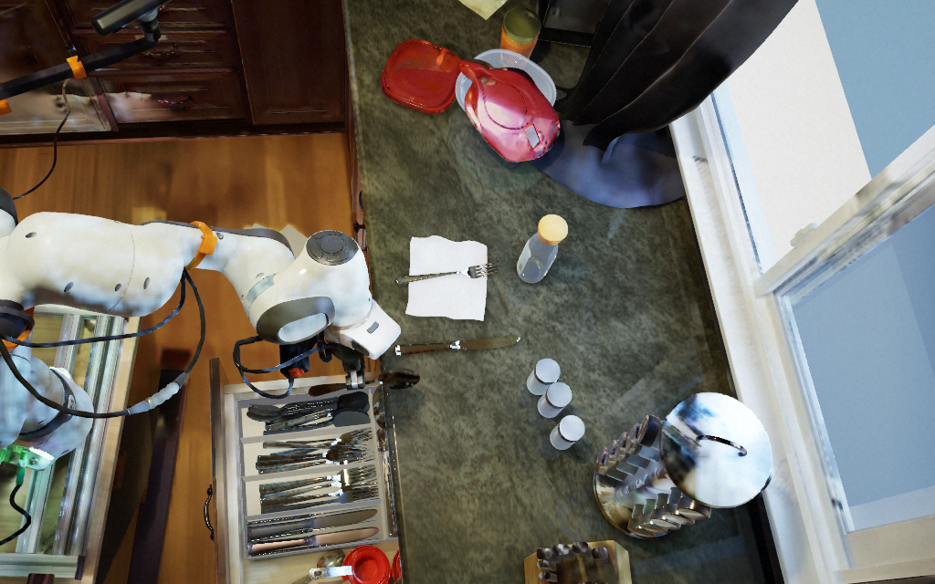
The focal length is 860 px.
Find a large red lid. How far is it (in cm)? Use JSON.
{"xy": [530, 123], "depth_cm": 166.6}
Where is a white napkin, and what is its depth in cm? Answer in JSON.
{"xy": [471, 292], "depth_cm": 161.3}
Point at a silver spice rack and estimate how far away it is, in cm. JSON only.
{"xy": [708, 424], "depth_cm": 122.2}
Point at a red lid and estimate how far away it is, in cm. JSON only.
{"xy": [407, 67], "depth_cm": 177.0}
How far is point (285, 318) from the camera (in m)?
1.164
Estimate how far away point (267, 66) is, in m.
2.350
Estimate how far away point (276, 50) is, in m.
2.286
